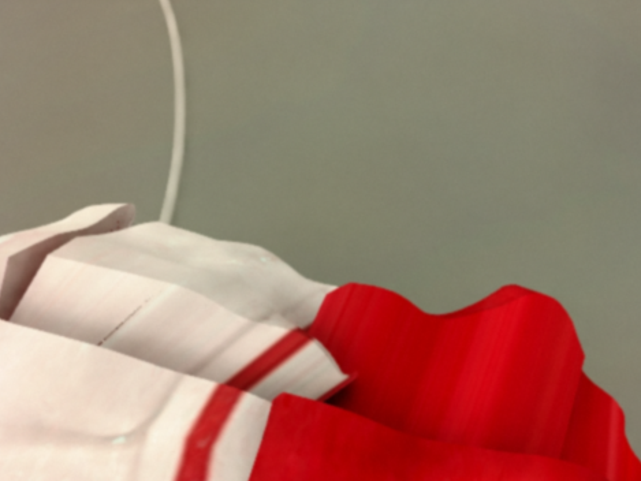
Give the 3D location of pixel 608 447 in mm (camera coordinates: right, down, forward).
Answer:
(51, 37, 122)

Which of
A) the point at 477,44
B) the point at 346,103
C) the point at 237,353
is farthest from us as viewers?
the point at 477,44

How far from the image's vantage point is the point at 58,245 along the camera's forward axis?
0.126 meters

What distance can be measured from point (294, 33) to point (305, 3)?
0.103 feet

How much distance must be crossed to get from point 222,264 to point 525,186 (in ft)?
0.905

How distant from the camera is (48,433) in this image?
0.089m

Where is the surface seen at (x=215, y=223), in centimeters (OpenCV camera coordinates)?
(-5.4, -0.9, 35.6)

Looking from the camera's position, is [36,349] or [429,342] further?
[429,342]

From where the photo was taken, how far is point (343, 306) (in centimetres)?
12.4

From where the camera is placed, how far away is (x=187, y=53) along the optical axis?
430 millimetres

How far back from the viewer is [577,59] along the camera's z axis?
0.430m

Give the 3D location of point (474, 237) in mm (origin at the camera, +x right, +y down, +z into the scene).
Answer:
(79, -2, 353)

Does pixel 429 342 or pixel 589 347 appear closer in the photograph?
pixel 429 342

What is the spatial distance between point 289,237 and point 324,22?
0.171 meters

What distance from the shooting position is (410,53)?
432 millimetres

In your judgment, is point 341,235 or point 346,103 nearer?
point 341,235

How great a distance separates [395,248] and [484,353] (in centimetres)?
22.7

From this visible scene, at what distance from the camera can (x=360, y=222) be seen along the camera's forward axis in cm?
35.7

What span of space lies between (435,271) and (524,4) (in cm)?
22.4

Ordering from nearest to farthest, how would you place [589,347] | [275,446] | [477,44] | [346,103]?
[275,446] < [589,347] < [346,103] < [477,44]

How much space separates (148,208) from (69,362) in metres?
0.273

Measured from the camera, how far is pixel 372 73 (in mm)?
421

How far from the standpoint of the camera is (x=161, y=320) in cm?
11.2
